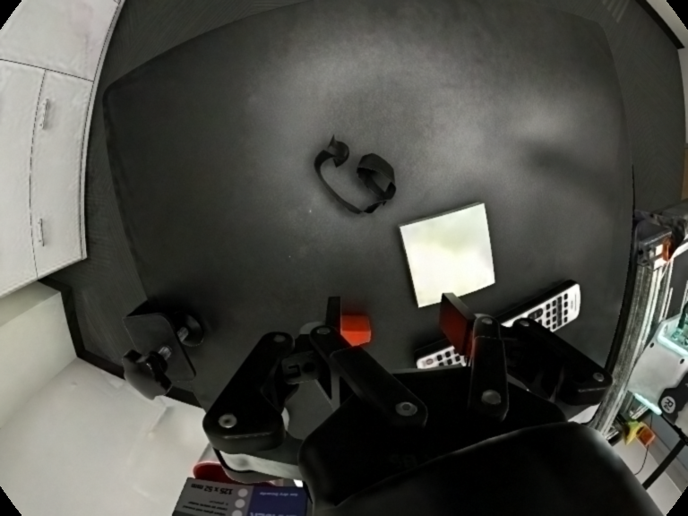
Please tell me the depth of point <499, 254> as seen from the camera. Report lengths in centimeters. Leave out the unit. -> 24.4
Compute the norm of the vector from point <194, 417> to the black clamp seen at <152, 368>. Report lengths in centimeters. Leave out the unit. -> 136.8
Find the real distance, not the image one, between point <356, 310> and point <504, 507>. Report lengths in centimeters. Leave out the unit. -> 23.7
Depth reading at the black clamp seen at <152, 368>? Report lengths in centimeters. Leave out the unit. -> 17.6
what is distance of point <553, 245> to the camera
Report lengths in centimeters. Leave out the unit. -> 24.2
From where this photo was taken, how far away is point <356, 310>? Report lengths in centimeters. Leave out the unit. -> 25.9
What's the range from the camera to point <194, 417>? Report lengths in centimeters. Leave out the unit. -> 115.9
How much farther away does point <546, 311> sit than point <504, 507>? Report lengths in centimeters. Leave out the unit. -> 21.8
